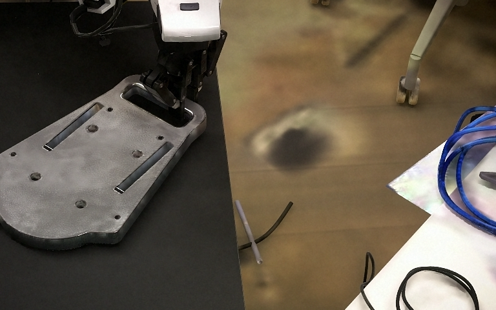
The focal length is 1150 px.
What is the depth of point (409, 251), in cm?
135.9
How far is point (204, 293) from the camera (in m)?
1.266
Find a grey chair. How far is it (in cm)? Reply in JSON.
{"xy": [414, 61], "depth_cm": 254.5}
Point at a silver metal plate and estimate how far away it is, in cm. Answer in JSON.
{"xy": [110, 163], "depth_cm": 136.2}
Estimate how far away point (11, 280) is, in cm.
126.3
